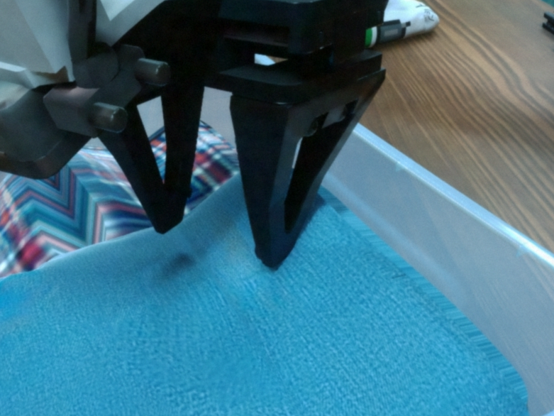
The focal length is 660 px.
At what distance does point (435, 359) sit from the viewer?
0.654ft

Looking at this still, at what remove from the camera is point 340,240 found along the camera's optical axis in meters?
0.246

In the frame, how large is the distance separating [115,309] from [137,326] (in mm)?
12

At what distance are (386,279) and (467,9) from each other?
78.4 cm

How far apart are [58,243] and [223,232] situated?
0.314ft

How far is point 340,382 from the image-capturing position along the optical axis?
207mm

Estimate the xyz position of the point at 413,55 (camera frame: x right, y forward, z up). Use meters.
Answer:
(0.164, 0.785, 0.183)

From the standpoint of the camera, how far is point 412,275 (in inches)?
10.18

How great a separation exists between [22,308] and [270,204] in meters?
0.102

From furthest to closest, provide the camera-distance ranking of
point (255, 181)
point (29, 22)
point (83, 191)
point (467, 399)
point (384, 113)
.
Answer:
point (384, 113), point (83, 191), point (255, 181), point (467, 399), point (29, 22)

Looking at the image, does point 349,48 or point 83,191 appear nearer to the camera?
point 349,48

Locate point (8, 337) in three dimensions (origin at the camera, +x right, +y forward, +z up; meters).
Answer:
(-0.094, 0.232, -0.045)

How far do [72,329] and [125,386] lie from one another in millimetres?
33

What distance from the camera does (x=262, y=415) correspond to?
204 mm

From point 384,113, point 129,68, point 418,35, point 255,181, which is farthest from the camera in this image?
point 418,35

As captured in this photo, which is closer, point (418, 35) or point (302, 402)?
point (302, 402)

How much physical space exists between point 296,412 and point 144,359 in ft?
0.176

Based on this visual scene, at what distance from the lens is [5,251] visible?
335 millimetres

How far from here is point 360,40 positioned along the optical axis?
21.0 cm

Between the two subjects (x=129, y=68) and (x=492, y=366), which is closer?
(x=129, y=68)

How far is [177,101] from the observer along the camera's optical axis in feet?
0.878

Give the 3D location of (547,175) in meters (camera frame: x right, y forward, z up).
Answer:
(0.226, 0.542, 0.027)

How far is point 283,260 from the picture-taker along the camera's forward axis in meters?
0.254
